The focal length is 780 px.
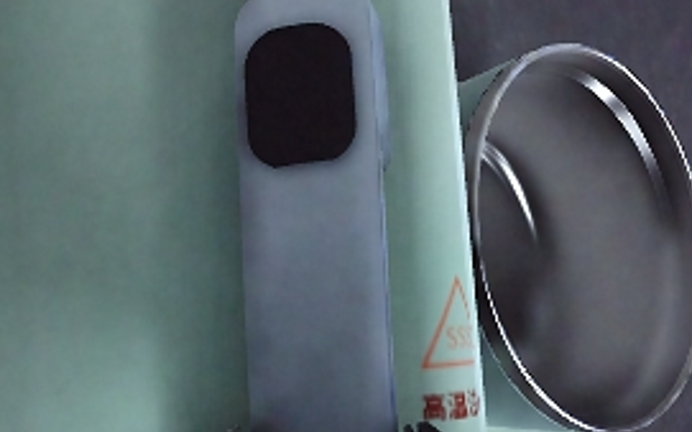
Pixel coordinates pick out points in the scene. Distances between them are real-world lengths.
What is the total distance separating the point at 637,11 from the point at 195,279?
22.69 inches

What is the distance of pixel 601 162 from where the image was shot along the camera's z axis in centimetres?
38.7

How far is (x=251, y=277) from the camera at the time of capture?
0.124 metres

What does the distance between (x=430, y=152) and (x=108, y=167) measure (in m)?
0.069

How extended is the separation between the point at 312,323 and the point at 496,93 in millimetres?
189

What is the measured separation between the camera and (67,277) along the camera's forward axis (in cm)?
16.8

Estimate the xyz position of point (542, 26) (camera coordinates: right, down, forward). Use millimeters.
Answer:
(136, -130, 562)

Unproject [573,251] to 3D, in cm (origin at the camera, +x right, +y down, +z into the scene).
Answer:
(11.8, 1.9, 41.3)

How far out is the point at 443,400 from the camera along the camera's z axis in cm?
15.2

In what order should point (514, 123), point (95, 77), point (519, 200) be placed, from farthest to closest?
point (519, 200)
point (514, 123)
point (95, 77)

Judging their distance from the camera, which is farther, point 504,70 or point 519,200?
point 519,200

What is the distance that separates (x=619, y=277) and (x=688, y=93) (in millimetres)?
350

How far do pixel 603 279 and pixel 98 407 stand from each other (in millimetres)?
297

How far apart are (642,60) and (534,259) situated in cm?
29.2

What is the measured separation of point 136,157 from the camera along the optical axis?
0.555ft

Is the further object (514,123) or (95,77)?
(514,123)

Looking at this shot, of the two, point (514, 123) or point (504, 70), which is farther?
point (514, 123)

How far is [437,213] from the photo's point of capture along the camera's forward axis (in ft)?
0.522

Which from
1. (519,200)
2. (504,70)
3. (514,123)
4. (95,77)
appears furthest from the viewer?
(519,200)

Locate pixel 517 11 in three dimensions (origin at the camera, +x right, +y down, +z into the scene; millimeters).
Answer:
(115, -137, 547)

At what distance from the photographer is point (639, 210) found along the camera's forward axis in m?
0.383

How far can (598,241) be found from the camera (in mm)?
401

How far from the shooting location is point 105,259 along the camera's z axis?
167mm
